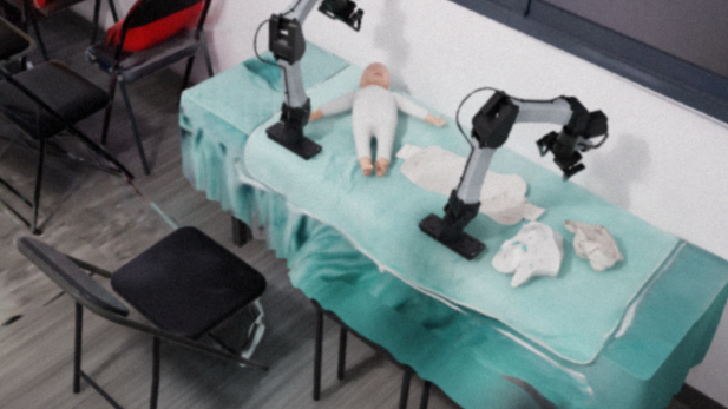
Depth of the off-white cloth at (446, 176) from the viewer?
2.74 meters
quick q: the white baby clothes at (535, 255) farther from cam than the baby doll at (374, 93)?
no
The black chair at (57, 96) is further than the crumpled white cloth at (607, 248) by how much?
0.93 meters
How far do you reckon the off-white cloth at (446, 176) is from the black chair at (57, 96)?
1.63 meters
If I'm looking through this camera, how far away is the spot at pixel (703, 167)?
2.50 meters
